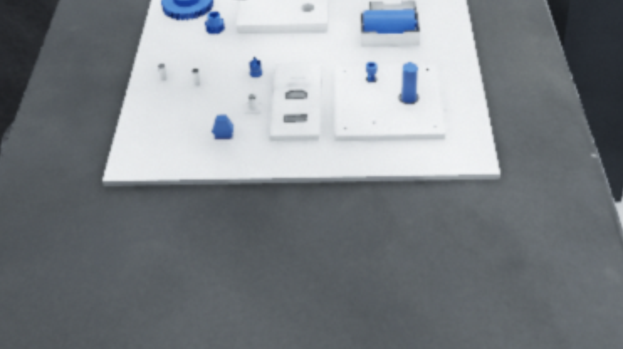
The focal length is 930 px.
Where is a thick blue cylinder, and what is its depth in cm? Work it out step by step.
Location: (378, 20)
Edge pixels: (362, 22), (416, 20)
Size in the image = √((416 - 362)² + (22 - 20)²) = 54 px
Real size ≈ 6.0 cm
Depth = focal length × real size / size in the image = 930 × 6.0 / 54 = 103.3 cm
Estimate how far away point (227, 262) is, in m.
0.83
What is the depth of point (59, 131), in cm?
97.1
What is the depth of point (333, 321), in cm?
77.5
